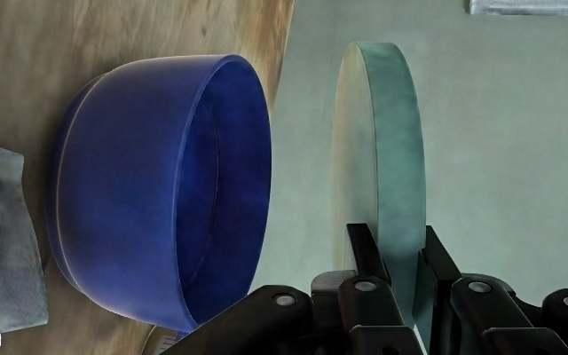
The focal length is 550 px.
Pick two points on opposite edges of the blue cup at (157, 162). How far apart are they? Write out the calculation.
Real size ≈ 9.2 cm
Edge pixels: (157, 57), (157, 325)
Size in the image = 325 - 57 = 268 px
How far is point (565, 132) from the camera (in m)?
0.403
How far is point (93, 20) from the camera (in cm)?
20.2
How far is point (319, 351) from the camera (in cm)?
11.6
